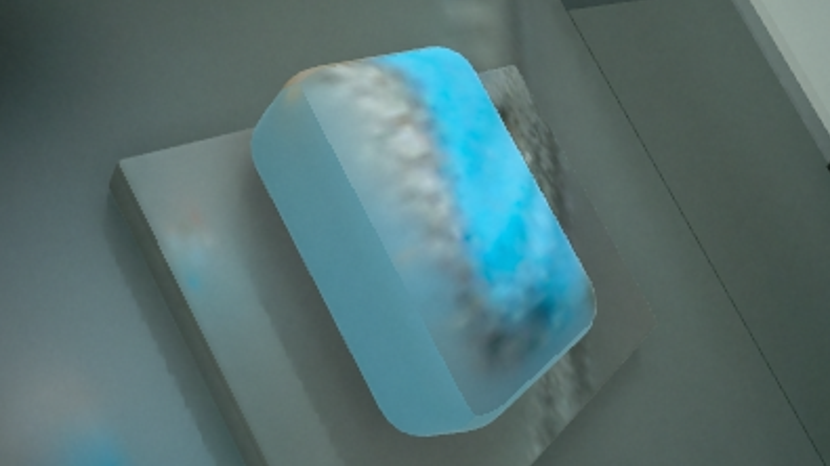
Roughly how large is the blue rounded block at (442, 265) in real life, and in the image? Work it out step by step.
Actual size ≈ 8.3 cm
Edges: (335, 63), (514, 399)
Size in the image = √((514 − 335)² + (399 − 63)²) = 381 px
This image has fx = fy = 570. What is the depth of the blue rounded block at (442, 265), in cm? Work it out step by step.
Distance = focal length × actual size / size in the image = 570 × 8.3 / 381 = 12.4 cm
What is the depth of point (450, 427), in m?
0.120
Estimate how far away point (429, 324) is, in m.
0.117
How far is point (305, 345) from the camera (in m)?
0.137
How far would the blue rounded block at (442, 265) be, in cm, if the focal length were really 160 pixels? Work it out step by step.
Distance = focal length × actual size / size in the image = 160 × 8.3 / 381 = 3.5 cm
